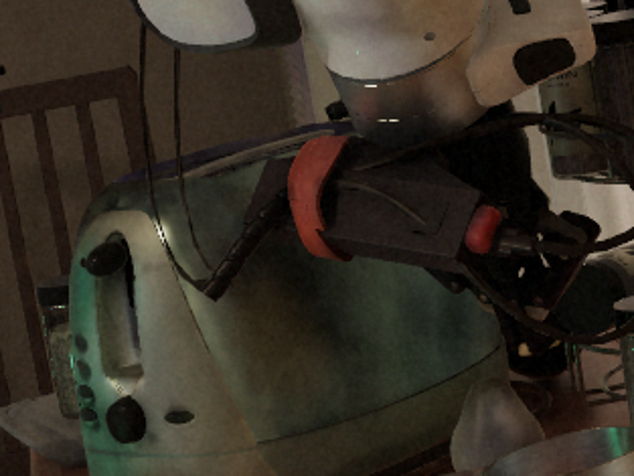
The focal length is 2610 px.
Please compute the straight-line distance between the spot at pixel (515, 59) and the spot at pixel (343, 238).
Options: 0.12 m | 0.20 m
0.12 m
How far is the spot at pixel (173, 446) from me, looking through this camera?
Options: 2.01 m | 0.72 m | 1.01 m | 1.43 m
1.43 m
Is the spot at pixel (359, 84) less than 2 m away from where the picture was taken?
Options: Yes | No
Yes
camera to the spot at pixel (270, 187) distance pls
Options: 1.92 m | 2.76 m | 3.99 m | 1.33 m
1.33 m
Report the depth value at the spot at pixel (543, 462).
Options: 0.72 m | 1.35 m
1.35 m
